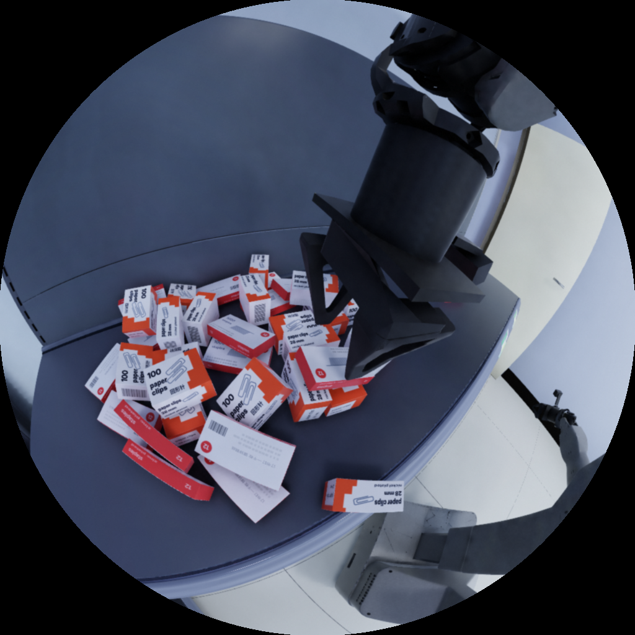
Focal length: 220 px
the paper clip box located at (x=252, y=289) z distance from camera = 231 mm
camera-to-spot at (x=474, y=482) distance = 811 mm
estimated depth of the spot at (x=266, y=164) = 218 mm
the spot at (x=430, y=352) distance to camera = 277 mm
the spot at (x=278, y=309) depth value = 279 mm
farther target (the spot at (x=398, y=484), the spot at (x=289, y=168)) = the spot at (x=289, y=168)
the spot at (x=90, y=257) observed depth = 151 mm
